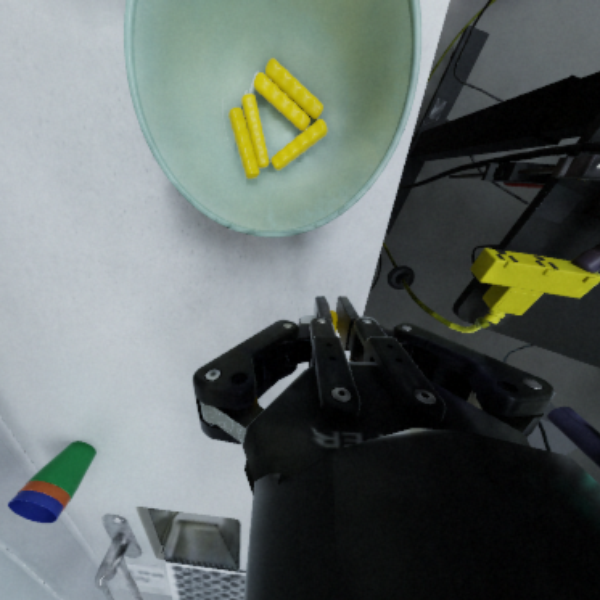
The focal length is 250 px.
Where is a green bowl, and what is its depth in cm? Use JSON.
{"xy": [182, 37], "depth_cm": 16.0}
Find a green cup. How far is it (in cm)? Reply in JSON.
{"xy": [39, 501], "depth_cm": 38.4}
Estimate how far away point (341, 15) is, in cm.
15.9
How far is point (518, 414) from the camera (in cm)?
8.3
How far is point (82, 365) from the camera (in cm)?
38.1
